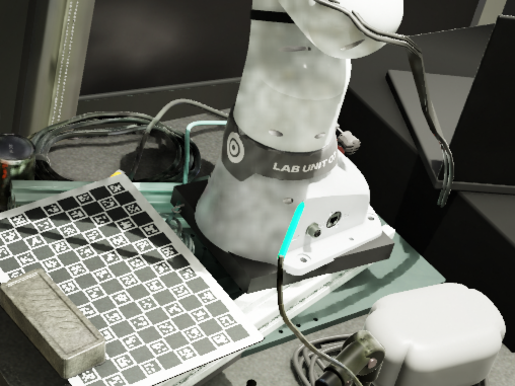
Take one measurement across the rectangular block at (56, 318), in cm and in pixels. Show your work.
True span ≈ 5.7 cm
Opposite edges: (30, 341), (74, 304)
Apparent span = sqrt((74 - 30)^2 + (341 - 304)^2) = 57 px
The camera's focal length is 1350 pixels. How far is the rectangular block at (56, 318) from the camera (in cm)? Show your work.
Depth = focal length * true span / apparent span = 1350 * 5.7 / 57 = 135.0 cm
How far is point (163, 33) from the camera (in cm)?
243.8
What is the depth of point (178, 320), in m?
1.380
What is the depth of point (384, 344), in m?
1.408
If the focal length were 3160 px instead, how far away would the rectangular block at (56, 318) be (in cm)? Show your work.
Depth = focal length * true span / apparent span = 3160 * 5.7 / 57 = 316.0 cm
